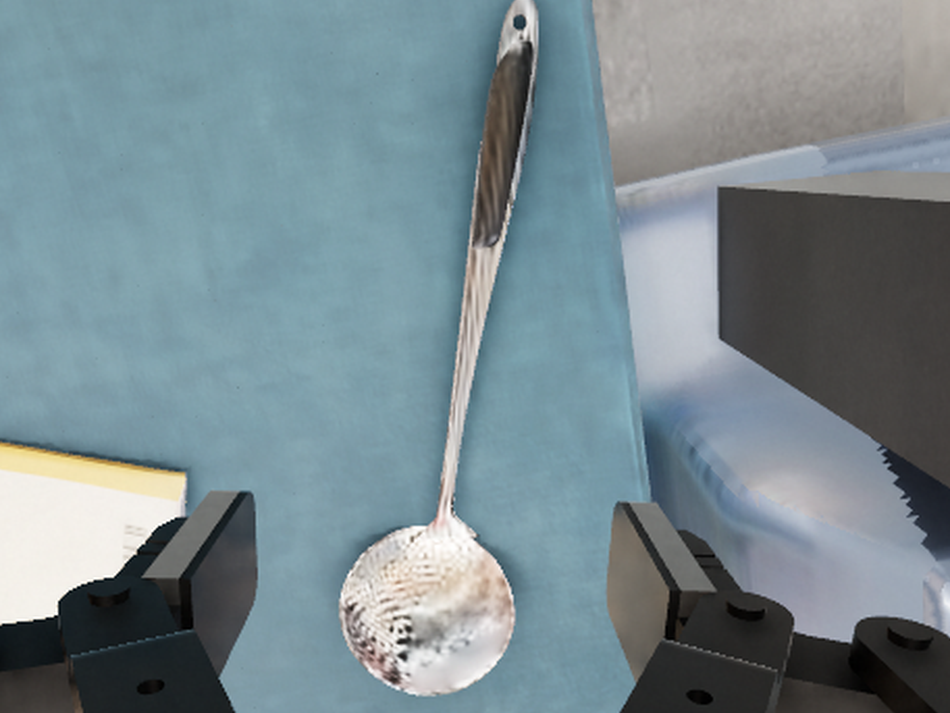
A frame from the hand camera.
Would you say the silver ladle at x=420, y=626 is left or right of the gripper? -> The silver ladle? left.
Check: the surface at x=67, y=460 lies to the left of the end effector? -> yes
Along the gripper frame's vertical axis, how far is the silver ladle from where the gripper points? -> Moving 12.5 cm down aligns it.
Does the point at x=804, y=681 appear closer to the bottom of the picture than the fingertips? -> Yes.
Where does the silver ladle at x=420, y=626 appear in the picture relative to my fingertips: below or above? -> In the picture, the silver ladle at x=420, y=626 is below the fingertips.
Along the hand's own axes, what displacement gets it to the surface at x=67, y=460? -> It's 16.0 cm left, 5.0 cm down and 20.3 cm forward.
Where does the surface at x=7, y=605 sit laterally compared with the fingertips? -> Around 19.7 cm left.
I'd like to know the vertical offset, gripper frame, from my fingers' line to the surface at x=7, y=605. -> Should be 12.0 cm down.
